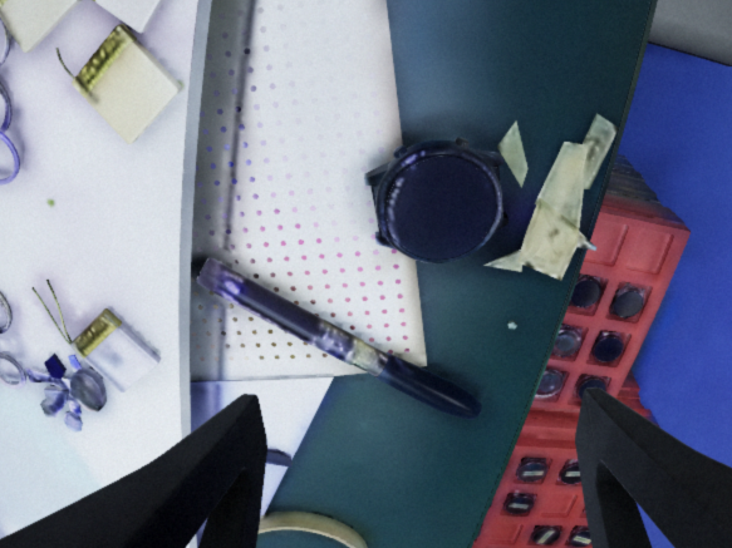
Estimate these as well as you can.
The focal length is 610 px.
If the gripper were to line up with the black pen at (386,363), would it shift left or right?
Left.
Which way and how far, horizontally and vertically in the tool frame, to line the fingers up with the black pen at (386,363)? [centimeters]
1.1 cm to the left, then 8.5 cm down.
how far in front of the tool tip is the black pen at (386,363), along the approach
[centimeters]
Approx. 12.8 cm.
